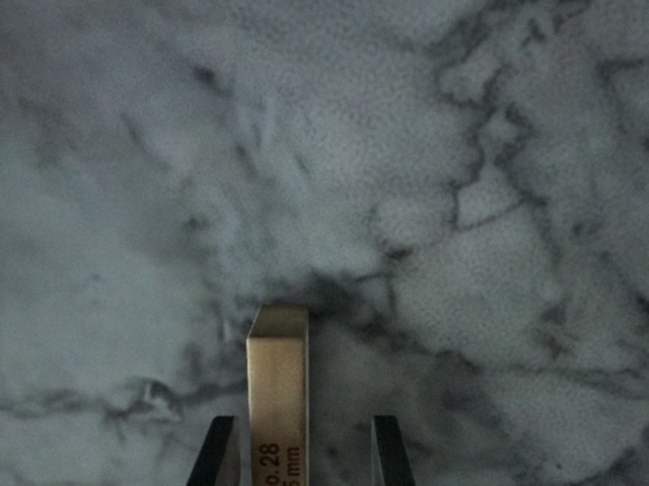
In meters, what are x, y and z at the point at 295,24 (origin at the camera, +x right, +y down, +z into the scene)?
(-0.008, -0.058, 0.111)

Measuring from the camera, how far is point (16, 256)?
0.123 metres

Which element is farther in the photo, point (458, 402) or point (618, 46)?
point (458, 402)

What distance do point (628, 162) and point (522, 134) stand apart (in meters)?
0.032

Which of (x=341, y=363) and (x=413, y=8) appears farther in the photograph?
(x=341, y=363)

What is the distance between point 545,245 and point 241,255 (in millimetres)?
90

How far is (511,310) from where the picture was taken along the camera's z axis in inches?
5.02

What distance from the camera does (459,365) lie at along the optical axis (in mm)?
131

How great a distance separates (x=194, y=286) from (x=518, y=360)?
0.339 ft

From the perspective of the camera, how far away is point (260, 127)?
0.116m

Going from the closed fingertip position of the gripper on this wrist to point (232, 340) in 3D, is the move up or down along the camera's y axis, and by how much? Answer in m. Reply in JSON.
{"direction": "up", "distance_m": 0.027}

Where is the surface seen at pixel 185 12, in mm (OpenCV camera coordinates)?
(-37, -61, 110)

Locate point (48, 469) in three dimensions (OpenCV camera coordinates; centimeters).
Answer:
(-9.1, 7.5, 13.7)

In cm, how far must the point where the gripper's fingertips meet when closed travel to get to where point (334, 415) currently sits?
1.8

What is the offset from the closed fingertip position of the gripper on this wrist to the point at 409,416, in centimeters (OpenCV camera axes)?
(3.2, -0.1, 1.7)

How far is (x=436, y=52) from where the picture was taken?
11.2 cm

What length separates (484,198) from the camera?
121 mm

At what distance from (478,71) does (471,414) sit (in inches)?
4.13

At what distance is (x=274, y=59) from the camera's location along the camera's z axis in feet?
0.369

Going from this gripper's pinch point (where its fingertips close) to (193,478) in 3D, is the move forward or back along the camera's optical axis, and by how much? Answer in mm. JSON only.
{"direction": "back", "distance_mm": 28}

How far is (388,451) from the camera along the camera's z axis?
9.8 centimetres

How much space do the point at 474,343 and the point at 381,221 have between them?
0.160ft

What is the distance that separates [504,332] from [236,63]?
0.112m

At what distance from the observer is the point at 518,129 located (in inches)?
4.59
